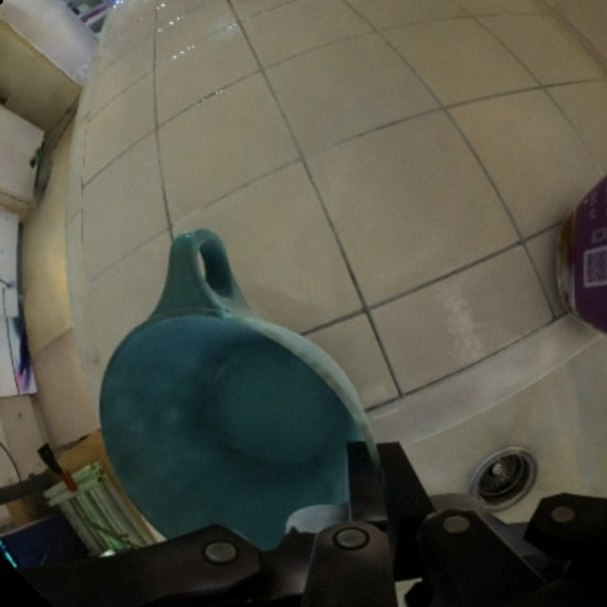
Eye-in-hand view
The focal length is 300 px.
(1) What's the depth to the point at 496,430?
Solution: Its depth is about 31.7 centimeters.
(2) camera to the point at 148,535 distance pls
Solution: 38.1 centimeters from the camera.
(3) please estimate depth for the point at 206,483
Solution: Approximately 11.6 centimeters.
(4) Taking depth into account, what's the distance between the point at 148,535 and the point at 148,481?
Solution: About 51.1 centimeters apart.
